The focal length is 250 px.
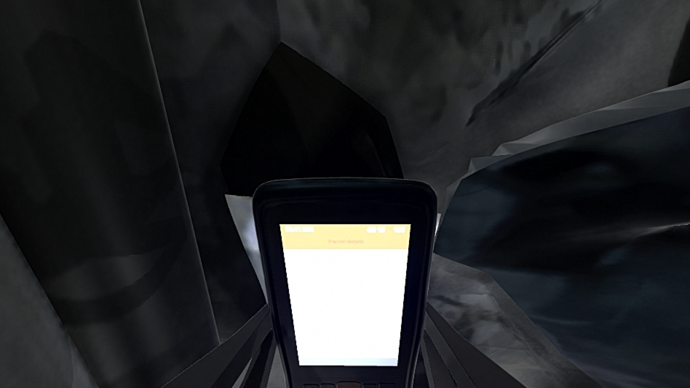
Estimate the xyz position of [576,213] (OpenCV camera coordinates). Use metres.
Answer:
(0.136, 0.011, 0.139)

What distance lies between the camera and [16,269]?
88mm

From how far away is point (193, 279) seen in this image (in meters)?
0.159

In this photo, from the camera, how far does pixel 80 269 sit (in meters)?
0.106

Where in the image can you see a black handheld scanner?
(331,258)

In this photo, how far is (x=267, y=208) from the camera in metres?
0.097

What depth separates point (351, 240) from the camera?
101mm

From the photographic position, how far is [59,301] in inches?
4.29

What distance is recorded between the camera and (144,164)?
0.382 feet

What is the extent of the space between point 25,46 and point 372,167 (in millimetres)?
149

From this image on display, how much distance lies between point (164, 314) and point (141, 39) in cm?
13.3

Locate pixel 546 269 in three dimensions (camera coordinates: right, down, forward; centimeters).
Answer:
(14.9, 5.5, 17.7)

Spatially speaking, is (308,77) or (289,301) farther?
(308,77)

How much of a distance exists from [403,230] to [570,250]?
0.147 metres

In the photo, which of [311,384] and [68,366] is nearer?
[68,366]

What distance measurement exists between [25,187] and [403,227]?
134 millimetres

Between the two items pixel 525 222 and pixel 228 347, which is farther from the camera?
pixel 525 222

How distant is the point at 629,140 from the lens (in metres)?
0.112
